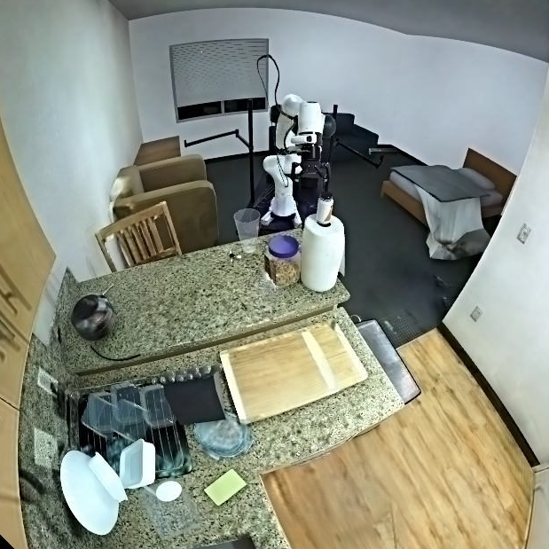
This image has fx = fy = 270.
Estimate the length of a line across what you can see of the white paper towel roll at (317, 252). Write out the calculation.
Actual size: about 15.9 cm
Endpoints: (301, 252), (344, 253)
Apparent size = sqrt((344 - 301)^2 + (253 - 252)^2) = 43 px
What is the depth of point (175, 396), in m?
0.680
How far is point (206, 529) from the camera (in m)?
0.502
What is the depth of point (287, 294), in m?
1.053
